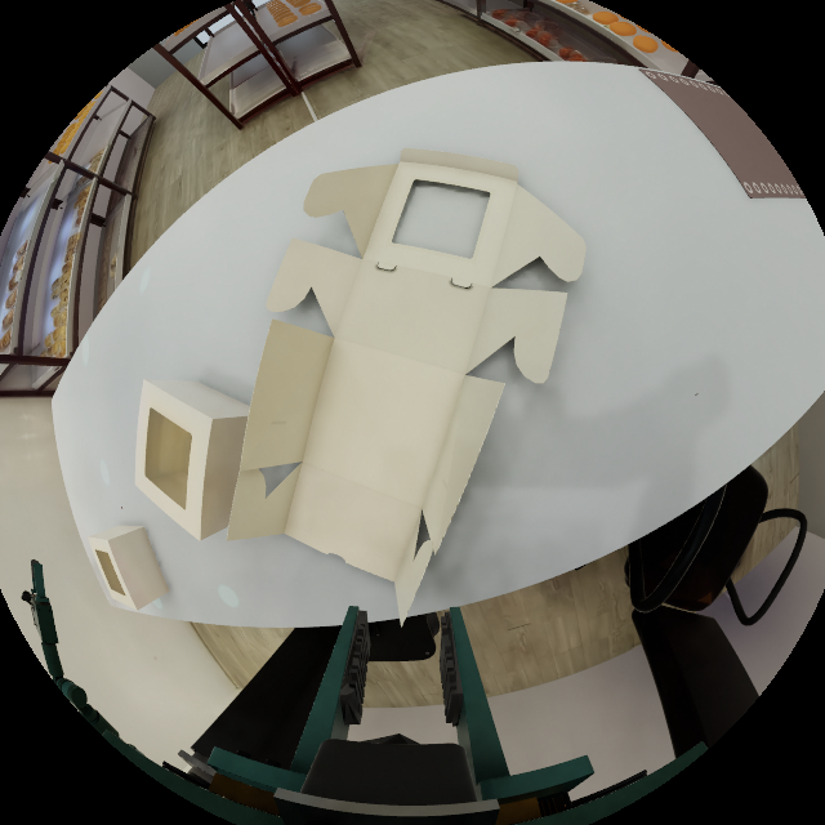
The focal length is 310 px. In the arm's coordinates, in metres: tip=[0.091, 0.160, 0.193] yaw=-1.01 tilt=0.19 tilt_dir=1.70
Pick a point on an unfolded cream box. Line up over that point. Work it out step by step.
Unfolded cream box: at (397, 405)
Spot straight below the gripper: (432, 533)
Gap right in the picture: about -0.036 m
Gap up in the picture: about 0.090 m
Picture right, in the arm's axes = (cos(yaw), sin(yaw)) = (cos(-1.01), sin(-1.01)) = (0.532, -0.847)
Picture up, in the arm's axes = (-sin(yaw), cos(yaw)) = (0.847, 0.532)
Move = gap right * picture right + gap up * picture up = -0.036 * (0.532, -0.847) + 0.090 * (0.847, 0.532) = (0.057, 0.078) m
Goal = tip + move = (0.091, 0.160) + (0.057, 0.078) = (0.148, 0.238) m
Length of the move = sqrt(0.057^2 + 0.078^2) = 0.097 m
Already lined up (within 0.02 m)? 0.097 >= 0.02, so no
